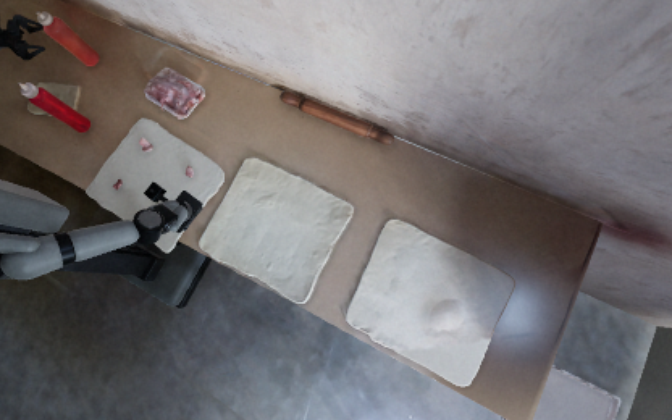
- Checking: how far is the brown wooden rolling pin located at column 340, row 118 from my camera right now in centimetres? Round it.
= 115
- how far is the orange-red squeeze bottle located at column 62, row 29 from the brown wooden rolling pin located at column 340, row 118 in real life
(Unit: centimetres) Round it.
= 99
- Check if the red squeeze bottle located at column 75, row 121 is closer to camera than pixel column 189, row 256.
= yes
- What is the Euclidean distance between the pale dough sheet located at column 453, row 293 and the red squeeze bottle located at column 75, row 121 in centimetres? Round it.
= 137
- How much distance lies between pixel column 189, row 256 and pixel column 214, row 189, point to point in centimetres? Round it.
= 79
- I'm wondering how far pixel column 13, row 47 is from pixel column 189, row 204. (Unit: centimetres) Round it.
= 90
- Pixel column 210, row 246 is how far from pixel column 281, row 288 in centimetres? Round it.
= 27
- how much deeper in the frame is pixel column 210, row 246 than pixel column 189, row 204
(Unit: centimetres) Round it.
= 19
